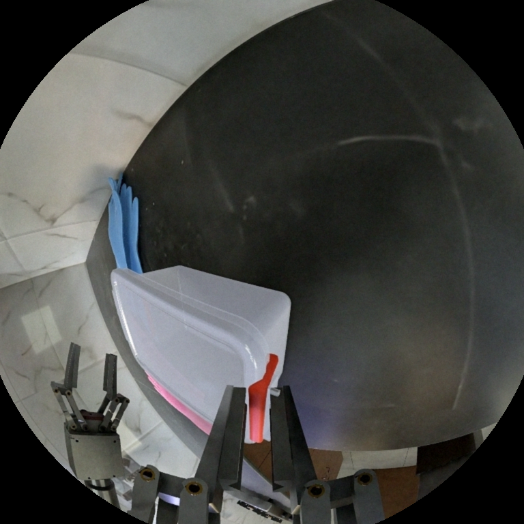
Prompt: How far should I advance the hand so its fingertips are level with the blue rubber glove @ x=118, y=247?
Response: That'd be 9.0 in.

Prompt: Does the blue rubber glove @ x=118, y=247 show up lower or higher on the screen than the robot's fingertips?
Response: In the photo, the blue rubber glove @ x=118, y=247 appears higher than the robot's fingertips.

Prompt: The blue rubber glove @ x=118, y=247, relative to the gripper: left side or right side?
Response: Confirmed: left.

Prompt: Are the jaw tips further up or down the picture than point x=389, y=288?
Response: In the picture, the jaw tips appear further down.

